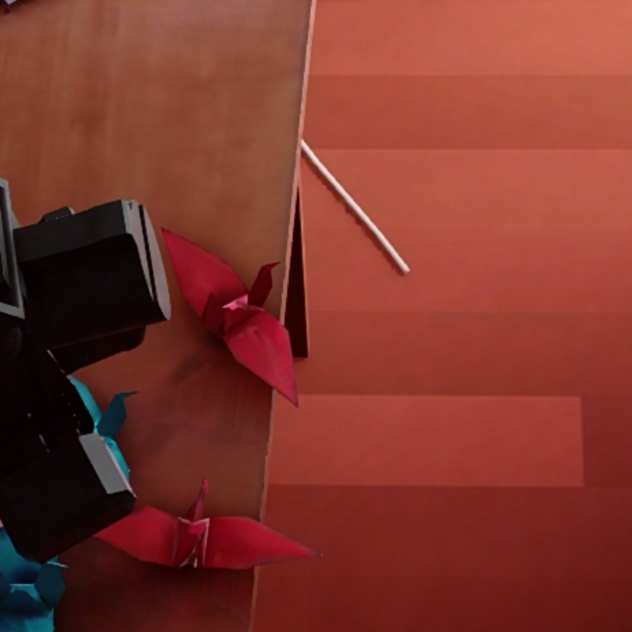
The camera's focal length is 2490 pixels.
[request] Order the spot at pixel [36, 29] and the teal origami crane near [11, 583] by distance to the camera: which is closest?
[reply] The teal origami crane near [11, 583]
[request] Order the spot at pixel [52, 357] and the spot at pixel [219, 422] by distance to the camera: which is closest?
[reply] The spot at pixel [52, 357]
[request] How far does the spot at pixel [106, 164] lie from the point of view of this shot? (Unit: m)
[reply] Approximately 1.48 m
[request] Say the depth of the spot at pixel [38, 586]. (Unit: m)
[reply] Approximately 1.31 m
[request] Please determine how far apart the spot at pixel [219, 391] and the teal origami crane near [11, 583] are. (Unit: m)
[reply] Approximately 0.16 m
[request] what depth is the spot at pixel [200, 591] at
(Unit: m)
[reply] Approximately 1.33 m
[request] How far does the spot at pixel [219, 391] lie from the point of view of this shot? (Unit: m)
[reply] Approximately 1.40 m
